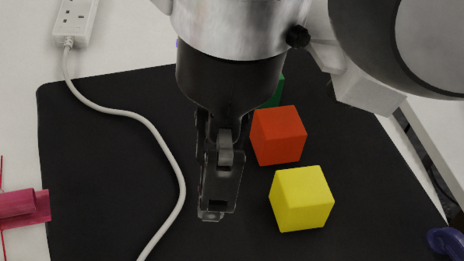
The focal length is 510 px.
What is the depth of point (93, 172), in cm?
60.6
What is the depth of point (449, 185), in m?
0.582
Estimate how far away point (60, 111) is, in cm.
66.9
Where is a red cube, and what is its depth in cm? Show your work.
Pixel: (268, 138)
Opposite edges: (274, 107), (281, 163)
Span in pixels = sqrt((281 - 274)^2 + (163 - 107)^2) = 56 px
True span: about 6.7 cm
Depth = focal length * true span / span in pixels = 510 * 6.7 / 56 = 61.0 cm
